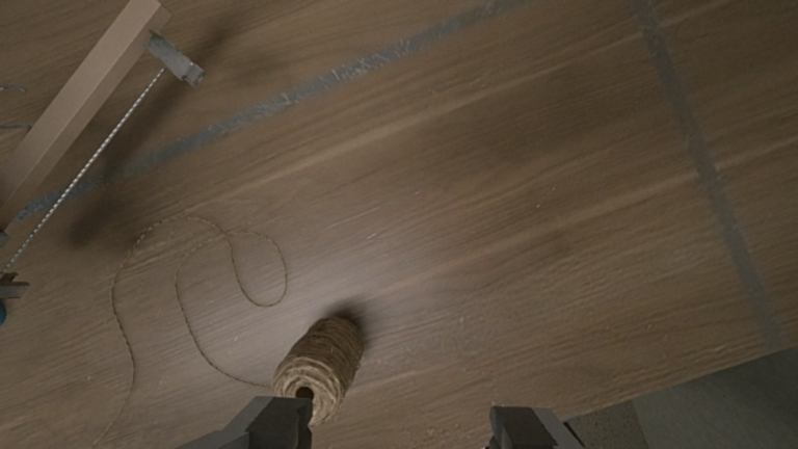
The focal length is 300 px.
Question: Need the left-right offset of the light brown bar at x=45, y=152 wrt the fingertips. Use cm. Roughly is fine. Leave out the unit. Positive means right.
Answer: -32

Question: With 30 centimetres more along my pointing direction, would I still be short of the light brown bar?
Answer: No

Question: The gripper needs to line up with pixel x=560, y=187; what side-to-side move does that take, in cm? Roughly is fine. Leave out the unit. Positive means right.
Answer: +18

Question: Camera view: pixel x=553, y=196 left or right of the gripper?
Answer: right

Question: Please say if pixel x=196, y=164 is on the left or right of the tool.
Answer: left

